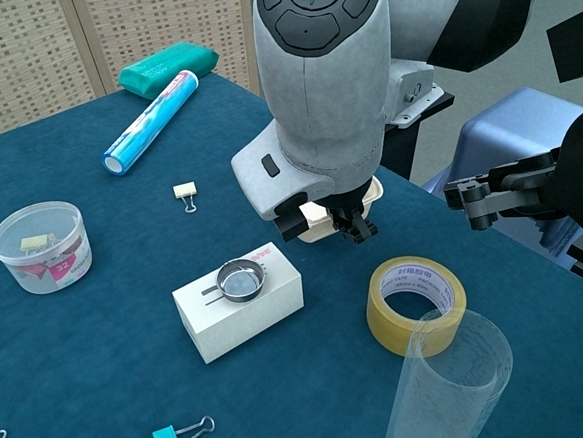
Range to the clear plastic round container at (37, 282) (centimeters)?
53.5

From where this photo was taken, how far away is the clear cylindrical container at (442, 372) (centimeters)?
36.2

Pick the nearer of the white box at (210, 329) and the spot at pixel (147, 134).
white box at (210, 329)

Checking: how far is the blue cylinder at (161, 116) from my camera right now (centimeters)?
79.2

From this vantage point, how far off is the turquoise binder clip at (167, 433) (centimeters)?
41.7

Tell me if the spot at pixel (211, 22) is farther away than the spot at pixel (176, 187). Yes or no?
Yes.

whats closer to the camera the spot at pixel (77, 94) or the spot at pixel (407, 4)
spot at pixel (407, 4)

